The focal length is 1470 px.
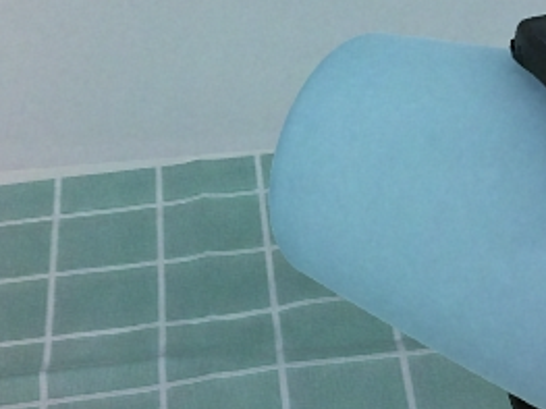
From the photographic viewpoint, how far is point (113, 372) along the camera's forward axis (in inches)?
22.84

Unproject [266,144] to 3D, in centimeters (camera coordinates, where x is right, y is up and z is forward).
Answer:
(-0.3, 2.8, 68.9)

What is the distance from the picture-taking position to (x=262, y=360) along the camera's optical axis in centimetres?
57.6

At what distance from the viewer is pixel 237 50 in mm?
655

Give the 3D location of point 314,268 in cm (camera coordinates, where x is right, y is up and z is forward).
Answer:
(0.9, -1.4, 31.5)

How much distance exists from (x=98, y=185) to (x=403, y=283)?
402mm

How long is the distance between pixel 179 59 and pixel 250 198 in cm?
7.0

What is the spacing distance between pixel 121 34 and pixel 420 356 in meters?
0.198

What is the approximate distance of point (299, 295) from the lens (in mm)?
606

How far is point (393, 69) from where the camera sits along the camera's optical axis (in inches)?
11.92

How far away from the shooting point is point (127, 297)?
0.619m

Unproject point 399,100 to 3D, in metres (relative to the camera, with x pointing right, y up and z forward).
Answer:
(0.025, 0.021, 0.296)

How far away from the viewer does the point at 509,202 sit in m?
0.275

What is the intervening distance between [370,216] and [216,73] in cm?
37.7

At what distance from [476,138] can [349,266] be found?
1.58 inches

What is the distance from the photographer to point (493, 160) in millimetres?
279

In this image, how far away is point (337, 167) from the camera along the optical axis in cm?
29.9
